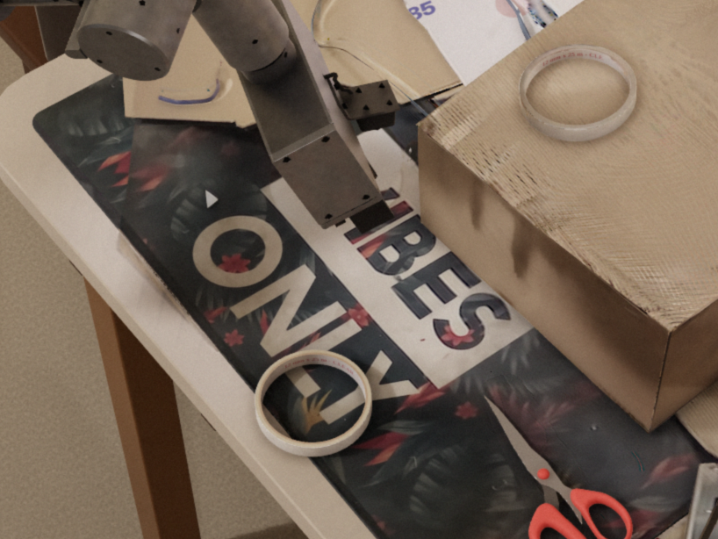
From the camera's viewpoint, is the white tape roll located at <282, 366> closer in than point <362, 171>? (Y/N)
N
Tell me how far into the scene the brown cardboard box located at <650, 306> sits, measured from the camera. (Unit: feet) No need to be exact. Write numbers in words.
four feet
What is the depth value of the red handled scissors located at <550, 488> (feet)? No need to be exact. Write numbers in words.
four feet
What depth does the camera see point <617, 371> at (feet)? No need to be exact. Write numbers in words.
four feet
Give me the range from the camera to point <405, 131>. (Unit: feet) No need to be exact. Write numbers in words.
five feet
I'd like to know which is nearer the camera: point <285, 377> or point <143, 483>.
point <285, 377>
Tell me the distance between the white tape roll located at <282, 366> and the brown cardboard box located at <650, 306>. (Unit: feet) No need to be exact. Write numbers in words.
one foot
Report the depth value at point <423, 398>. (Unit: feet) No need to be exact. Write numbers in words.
four feet
